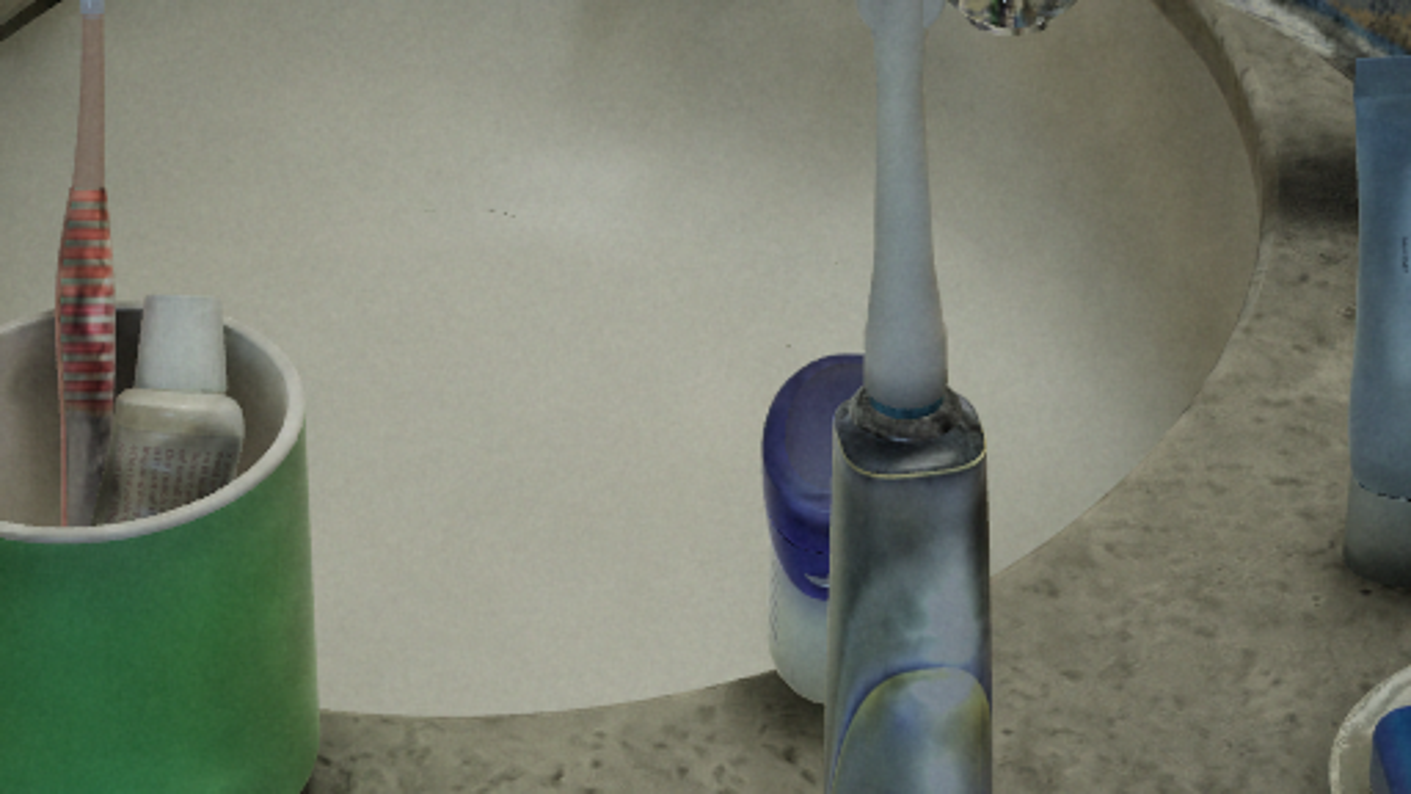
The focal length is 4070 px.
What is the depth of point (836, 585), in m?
0.60
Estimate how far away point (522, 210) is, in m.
1.17
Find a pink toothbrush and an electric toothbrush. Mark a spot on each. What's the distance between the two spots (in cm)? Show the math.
Pink toothbrush: at (89, 337), depth: about 76.6 cm
Electric toothbrush: at (905, 660), depth: about 59.6 cm
Offset in the image plane: about 15.4 cm
Depth offset = 76.6 - 59.6 = 17.0 cm
Total distance = sqrt(offset in the image plane^2 + depth offset^2) = sqrt(15.4^2 + 17.0^2) = 22.9 cm
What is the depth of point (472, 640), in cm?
104.1
